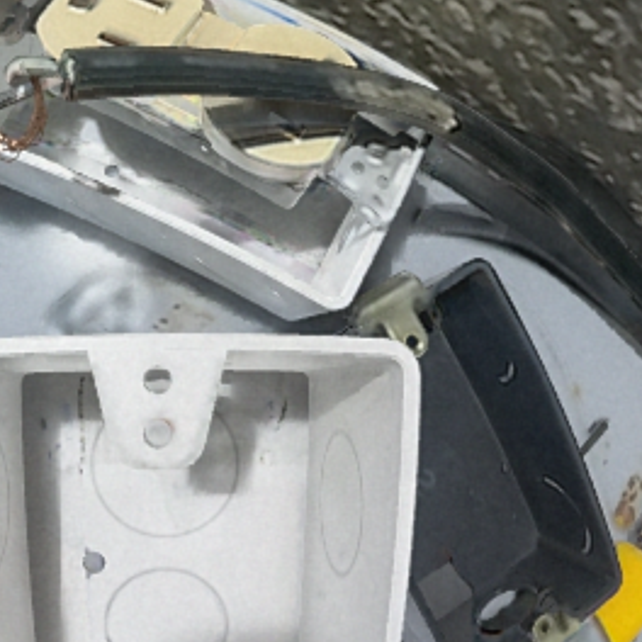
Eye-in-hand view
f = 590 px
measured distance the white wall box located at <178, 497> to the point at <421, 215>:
0.12 metres
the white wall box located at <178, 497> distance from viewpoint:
0.10 metres
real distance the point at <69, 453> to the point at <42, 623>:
0.03 metres
